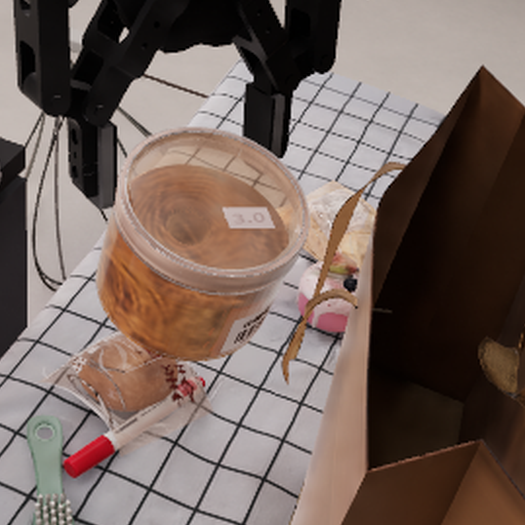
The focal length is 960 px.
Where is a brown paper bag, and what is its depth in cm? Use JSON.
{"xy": [455, 492], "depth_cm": 42.1}
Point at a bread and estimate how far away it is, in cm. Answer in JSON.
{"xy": [162, 403], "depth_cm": 74.0}
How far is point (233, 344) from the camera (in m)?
0.43
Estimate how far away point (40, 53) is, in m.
0.35
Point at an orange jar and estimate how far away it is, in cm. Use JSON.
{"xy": [188, 211], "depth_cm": 39.9}
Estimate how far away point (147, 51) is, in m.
0.36
